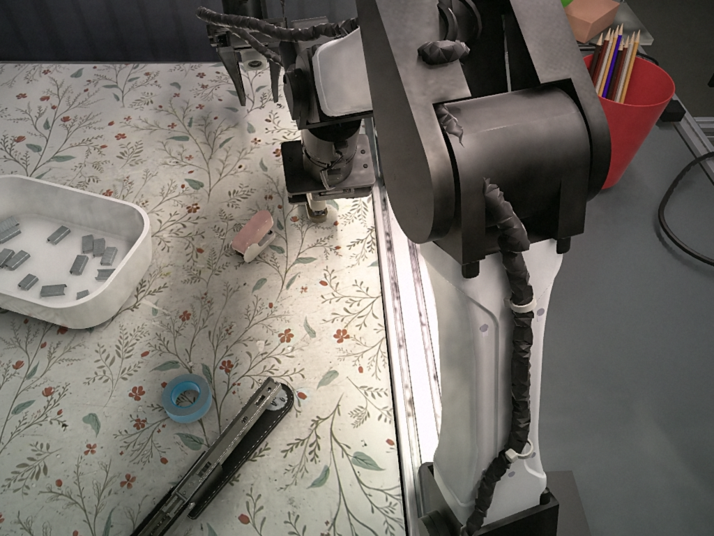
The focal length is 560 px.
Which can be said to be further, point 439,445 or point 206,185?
point 206,185

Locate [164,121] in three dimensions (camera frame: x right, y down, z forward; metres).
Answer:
(-0.310, -0.236, 0.894)

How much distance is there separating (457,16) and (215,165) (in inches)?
23.90

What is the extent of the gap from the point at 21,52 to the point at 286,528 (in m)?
1.031

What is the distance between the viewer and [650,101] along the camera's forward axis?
0.779 meters

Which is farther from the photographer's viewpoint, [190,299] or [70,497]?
[190,299]

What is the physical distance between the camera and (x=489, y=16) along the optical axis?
0.946 ft

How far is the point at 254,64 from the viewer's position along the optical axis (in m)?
0.824

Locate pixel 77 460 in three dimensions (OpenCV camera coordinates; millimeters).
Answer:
(-275, 189, 547)

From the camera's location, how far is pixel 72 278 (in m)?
0.684

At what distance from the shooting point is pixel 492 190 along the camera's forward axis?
0.800 feet

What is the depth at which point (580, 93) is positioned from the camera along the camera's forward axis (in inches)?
10.01

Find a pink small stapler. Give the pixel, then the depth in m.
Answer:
[248,243], 0.692 m

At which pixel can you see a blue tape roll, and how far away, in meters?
[185,415], 0.561 meters

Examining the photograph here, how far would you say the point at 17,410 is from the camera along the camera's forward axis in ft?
1.897

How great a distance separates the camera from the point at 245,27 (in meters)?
0.468

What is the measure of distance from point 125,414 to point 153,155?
42.0 cm

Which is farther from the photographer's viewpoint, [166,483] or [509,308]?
[166,483]

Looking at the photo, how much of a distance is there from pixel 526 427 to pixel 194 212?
1.906 feet

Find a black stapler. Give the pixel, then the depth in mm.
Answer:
(184, 495), 504 mm
